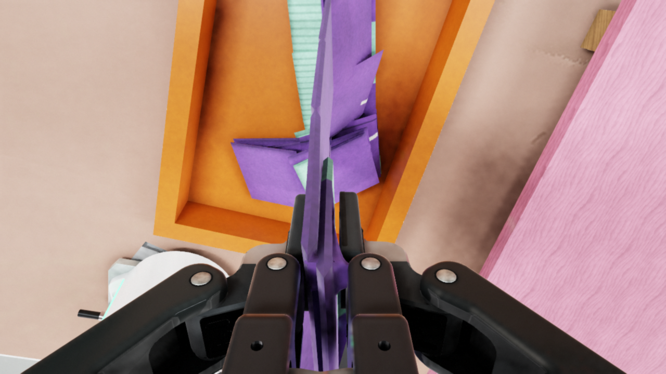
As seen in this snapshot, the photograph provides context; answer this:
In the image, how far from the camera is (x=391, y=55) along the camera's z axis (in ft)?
1.496

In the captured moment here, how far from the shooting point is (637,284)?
20.32 inches

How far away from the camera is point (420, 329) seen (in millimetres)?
106

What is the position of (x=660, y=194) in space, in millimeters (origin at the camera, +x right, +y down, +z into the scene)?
(356, 8, 459)

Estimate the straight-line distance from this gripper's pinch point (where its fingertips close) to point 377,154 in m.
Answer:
0.340

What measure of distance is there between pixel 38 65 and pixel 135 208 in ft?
0.623

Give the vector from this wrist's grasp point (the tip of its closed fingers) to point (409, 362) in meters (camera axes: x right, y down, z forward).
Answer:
(0.017, 0.022, -0.077)

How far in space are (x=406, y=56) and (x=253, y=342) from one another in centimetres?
42.3

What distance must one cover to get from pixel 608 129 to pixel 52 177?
625 mm

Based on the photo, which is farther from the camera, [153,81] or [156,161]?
[156,161]

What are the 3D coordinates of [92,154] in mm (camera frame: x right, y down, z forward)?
(-285, -39, 501)

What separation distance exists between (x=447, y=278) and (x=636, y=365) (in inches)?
25.88

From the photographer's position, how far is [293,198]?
478mm

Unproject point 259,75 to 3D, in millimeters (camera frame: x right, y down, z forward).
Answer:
(-80, -122, 461)

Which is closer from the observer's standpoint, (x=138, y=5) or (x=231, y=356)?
(x=231, y=356)

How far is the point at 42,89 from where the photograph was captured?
1.525 feet

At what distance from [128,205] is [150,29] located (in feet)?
0.721

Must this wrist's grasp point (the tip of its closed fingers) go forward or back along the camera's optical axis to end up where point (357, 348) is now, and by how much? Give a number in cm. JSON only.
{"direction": "back", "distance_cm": 7.4}

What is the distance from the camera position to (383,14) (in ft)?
1.434

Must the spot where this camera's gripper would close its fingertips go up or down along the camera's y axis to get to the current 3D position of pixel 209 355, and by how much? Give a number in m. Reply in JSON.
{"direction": "down", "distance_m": 0.032}

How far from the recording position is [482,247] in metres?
0.580

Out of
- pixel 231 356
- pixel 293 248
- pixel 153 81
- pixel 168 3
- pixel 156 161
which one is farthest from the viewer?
pixel 156 161

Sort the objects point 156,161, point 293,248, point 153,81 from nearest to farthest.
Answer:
point 293,248, point 153,81, point 156,161

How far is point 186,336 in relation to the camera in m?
0.115

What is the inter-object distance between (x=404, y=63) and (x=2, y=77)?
437 mm

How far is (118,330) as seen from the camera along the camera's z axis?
0.296 feet

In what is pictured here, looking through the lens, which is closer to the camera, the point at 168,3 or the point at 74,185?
the point at 168,3
